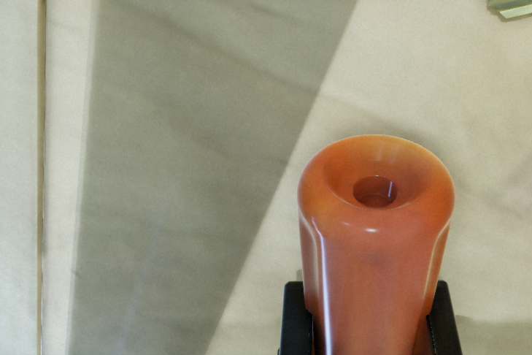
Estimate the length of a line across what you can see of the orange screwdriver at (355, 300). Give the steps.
True size ≈ 2.9 cm
Edge pixels: (305, 300), (433, 300)
Apparent size = 433 − 305 = 128 px
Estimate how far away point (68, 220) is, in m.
0.145
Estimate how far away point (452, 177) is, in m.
0.131
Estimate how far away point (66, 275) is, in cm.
16.2
